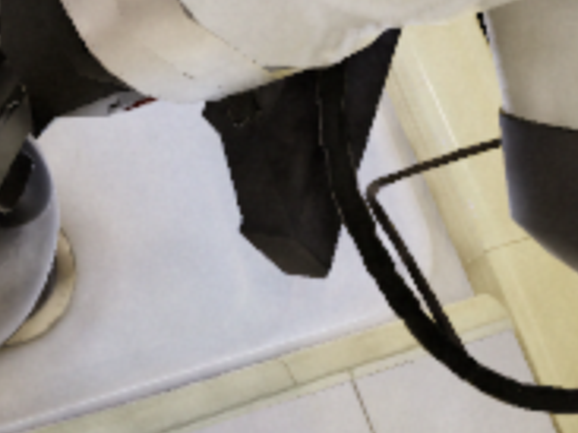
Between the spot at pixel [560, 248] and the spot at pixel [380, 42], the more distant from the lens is the spot at pixel [380, 42].
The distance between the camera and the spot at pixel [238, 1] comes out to 23 centimeters.
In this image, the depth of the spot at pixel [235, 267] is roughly 71 centimeters.
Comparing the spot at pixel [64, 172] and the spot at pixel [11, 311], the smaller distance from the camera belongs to the spot at pixel [11, 311].
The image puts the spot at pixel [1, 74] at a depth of 34 centimeters.
